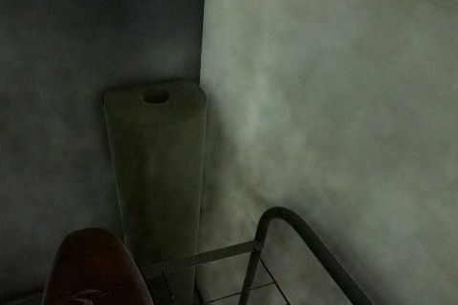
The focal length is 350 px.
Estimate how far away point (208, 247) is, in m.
0.680
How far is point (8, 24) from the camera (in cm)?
39.6
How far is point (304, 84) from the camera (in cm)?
30.5
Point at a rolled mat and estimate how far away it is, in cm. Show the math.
Pixel: (169, 215)
Opposite edges: (115, 179), (202, 166)
Span in the image = √((202 - 115)² + (179 - 166)²) = 88 px
Physical span ≈ 13.3 cm
Distance = focal length · physical span / span in the image = 350 · 13.3 / 88 = 52.9 cm
